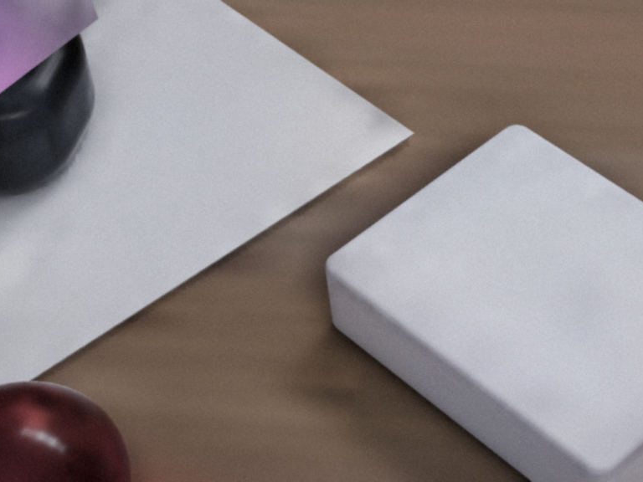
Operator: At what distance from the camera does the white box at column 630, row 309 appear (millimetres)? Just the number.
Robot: 421
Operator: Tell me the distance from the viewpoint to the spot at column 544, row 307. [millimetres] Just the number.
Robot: 424
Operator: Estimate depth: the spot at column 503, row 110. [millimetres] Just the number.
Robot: 506
